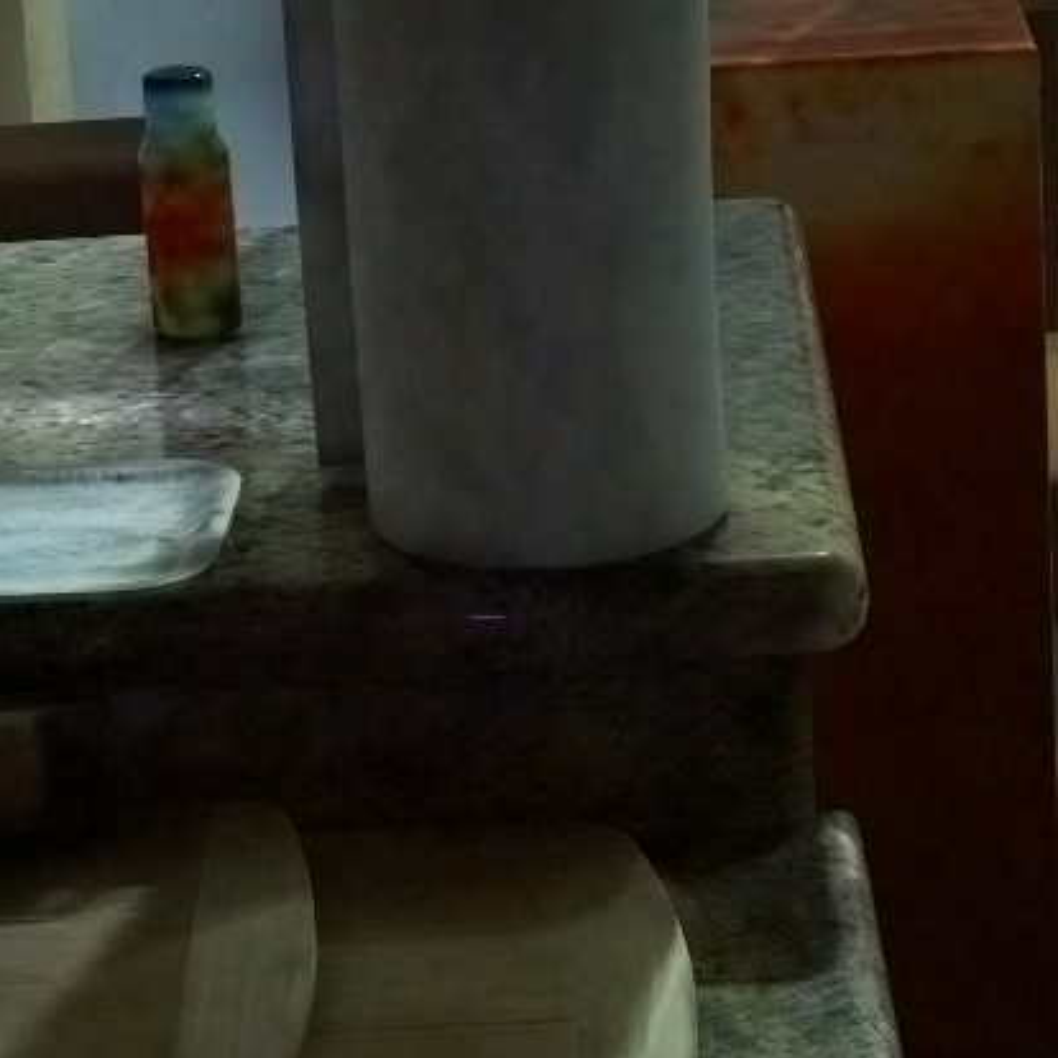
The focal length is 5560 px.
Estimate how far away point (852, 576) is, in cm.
199.8
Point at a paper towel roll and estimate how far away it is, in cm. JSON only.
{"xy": [489, 290], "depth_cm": 196.9}
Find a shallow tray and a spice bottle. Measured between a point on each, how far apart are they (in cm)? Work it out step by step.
Shallow tray: pixel (146, 504), depth: about 209.9 cm
Spice bottle: pixel (192, 136), depth: about 229.1 cm
Gap in the image plane: about 15.6 cm
Depth gap = 229.1 - 209.9 = 19.2 cm
Distance = sqrt(gap in the image plane^2 + depth gap^2) = sqrt(15.6^2 + 19.2^2) = 24.7 cm
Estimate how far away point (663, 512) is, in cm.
200.6
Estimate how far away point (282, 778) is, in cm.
206.3
